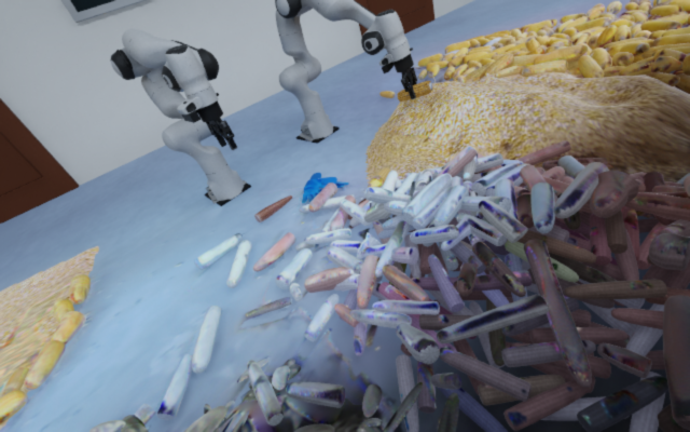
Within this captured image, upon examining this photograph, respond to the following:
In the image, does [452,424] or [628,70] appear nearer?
[452,424]

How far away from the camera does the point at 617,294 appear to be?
0.571 meters

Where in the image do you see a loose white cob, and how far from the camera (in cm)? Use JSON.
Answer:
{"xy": [243, 259], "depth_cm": 109.3}

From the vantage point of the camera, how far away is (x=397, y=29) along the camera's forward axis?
4.113 feet

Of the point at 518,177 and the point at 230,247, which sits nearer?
the point at 518,177

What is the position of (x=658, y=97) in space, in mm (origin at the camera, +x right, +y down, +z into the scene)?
(978, -369, 1020)

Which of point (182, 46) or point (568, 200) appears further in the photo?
point (182, 46)

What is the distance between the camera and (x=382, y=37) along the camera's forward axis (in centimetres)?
128.5

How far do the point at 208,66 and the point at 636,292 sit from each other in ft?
4.171

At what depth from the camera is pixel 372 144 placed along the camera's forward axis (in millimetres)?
1562

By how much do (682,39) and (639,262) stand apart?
4.001 feet

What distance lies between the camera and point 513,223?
0.641 metres

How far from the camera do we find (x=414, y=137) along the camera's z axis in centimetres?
134.6

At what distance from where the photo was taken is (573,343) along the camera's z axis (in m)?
0.521

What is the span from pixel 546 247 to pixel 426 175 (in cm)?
40.0

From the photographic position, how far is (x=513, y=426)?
0.515 m

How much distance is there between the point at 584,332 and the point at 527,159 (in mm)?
608

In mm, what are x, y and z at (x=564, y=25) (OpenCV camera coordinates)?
(1357, -1177, 2020)
